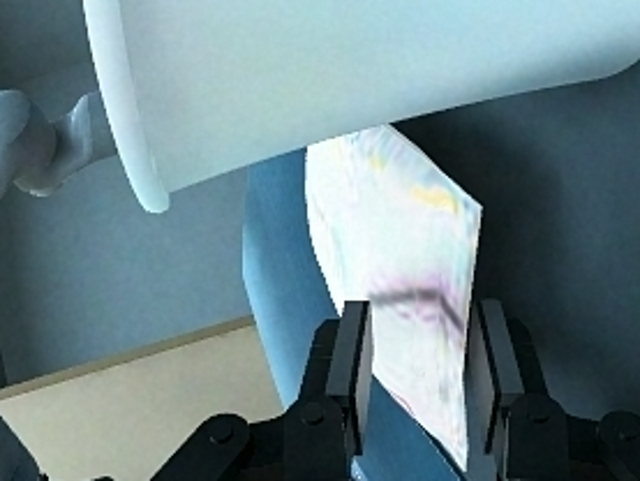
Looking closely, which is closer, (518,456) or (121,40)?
(121,40)

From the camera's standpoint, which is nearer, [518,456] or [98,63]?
[98,63]

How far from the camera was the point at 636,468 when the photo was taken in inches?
2.73

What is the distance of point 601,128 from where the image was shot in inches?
3.44

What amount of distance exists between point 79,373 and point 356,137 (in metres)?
1.395

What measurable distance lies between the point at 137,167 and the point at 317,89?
2.1 centimetres

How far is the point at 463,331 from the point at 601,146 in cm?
5.9

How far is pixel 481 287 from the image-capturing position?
0.148 m

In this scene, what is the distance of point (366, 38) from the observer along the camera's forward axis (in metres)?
0.048

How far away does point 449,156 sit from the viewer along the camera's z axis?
0.150 meters

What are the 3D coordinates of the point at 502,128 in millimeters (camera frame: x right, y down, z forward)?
(47, -30, 120)

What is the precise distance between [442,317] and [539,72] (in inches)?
3.17

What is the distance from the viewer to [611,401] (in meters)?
0.099

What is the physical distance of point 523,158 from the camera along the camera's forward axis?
0.115 metres

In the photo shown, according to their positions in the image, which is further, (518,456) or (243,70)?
(518,456)

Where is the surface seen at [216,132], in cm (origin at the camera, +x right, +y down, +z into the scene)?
(-1.1, -1.2, 5.1)

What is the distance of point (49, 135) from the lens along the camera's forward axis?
2.255 ft

